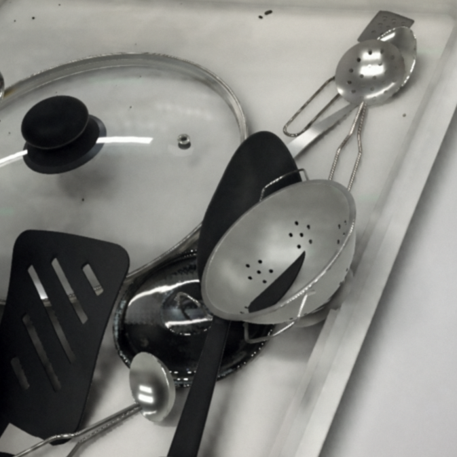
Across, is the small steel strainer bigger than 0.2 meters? No
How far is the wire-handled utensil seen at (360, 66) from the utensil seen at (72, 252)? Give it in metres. Around 0.252 meters
